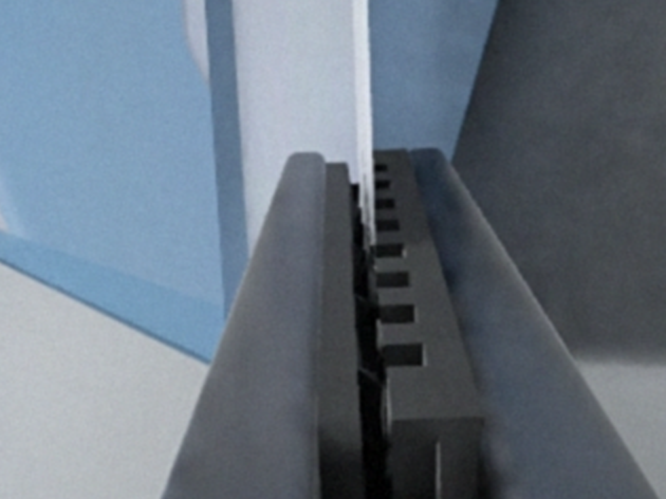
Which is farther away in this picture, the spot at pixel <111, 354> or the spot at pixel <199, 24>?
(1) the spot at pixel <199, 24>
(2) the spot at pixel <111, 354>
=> (2)
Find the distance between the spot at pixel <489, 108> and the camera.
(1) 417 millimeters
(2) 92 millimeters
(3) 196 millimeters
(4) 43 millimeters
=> (2)
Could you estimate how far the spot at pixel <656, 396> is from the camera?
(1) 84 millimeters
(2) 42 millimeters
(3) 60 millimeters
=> (1)
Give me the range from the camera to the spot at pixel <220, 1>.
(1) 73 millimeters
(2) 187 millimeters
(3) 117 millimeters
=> (3)
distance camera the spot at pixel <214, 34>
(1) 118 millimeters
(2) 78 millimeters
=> (1)
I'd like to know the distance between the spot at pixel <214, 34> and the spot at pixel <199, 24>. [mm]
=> 9 millimeters
